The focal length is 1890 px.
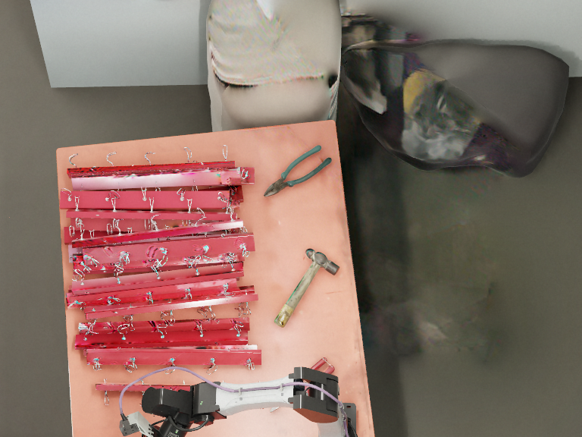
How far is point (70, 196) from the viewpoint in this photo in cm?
448.2

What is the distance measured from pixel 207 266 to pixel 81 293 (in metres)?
0.302

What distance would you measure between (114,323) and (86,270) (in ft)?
0.474

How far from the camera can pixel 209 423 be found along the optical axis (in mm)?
4026

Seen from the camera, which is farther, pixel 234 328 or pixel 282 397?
pixel 234 328

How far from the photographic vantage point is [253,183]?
457.7 centimetres

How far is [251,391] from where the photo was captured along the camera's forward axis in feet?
13.033

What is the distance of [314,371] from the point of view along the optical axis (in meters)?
3.960

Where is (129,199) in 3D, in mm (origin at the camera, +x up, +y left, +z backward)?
(46, 385, -4512)

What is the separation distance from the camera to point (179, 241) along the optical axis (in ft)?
14.574

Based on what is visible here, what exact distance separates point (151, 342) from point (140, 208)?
330 mm

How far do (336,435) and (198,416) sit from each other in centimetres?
33.7

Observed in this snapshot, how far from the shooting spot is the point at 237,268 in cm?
445.0

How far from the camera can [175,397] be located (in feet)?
13.211

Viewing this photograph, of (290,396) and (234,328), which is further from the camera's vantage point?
(234,328)

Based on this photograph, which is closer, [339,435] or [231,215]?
[339,435]

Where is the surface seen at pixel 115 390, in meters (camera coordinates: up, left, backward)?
(-0.397, 0.405, -4.365)

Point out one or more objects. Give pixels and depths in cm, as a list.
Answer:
- red rail (139, 359): 439.1 cm
